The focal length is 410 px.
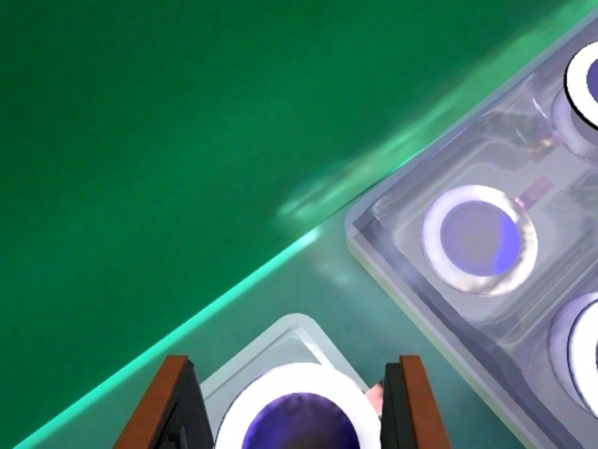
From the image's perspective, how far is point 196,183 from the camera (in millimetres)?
175

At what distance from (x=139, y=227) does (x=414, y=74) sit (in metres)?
0.14

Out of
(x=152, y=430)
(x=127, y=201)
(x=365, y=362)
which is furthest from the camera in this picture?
(x=127, y=201)

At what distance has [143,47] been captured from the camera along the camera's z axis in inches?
7.85

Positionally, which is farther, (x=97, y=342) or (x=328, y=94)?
(x=328, y=94)

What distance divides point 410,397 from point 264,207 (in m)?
0.11

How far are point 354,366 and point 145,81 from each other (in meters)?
0.15

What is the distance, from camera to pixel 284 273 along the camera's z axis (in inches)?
6.26

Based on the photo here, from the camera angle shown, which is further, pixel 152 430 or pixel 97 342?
pixel 97 342

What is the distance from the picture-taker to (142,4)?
0.682 feet

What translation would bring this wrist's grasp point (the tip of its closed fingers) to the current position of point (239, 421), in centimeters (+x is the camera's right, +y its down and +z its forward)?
(-1.4, 0.8, 0.9)

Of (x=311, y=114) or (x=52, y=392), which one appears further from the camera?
(x=311, y=114)

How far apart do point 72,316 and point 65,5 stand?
6.03 inches

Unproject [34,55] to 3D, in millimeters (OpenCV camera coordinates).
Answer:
(-123, -79, 202)

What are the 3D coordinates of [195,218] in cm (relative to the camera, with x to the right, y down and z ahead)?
(-4.2, -0.2, 17.0)

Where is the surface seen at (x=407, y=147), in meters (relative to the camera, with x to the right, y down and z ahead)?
(0.047, -0.034, 0.172)

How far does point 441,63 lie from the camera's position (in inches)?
7.27

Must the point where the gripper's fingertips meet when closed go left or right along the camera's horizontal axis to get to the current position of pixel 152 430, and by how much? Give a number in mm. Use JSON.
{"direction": "left", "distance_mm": 25}

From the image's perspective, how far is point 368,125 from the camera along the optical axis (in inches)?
6.98

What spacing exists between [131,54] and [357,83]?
0.11m

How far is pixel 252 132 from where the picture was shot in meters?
0.18

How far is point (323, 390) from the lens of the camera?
0.10 metres

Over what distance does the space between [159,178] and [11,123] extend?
0.07 meters

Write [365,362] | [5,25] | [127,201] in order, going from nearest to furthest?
[365,362] < [127,201] < [5,25]

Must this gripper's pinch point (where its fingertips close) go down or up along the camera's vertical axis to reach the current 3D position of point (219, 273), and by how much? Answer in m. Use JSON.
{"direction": "up", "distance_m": 0.021}

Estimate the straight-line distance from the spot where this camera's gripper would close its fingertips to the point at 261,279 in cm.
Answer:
7.1

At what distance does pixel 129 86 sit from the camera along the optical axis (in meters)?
0.19
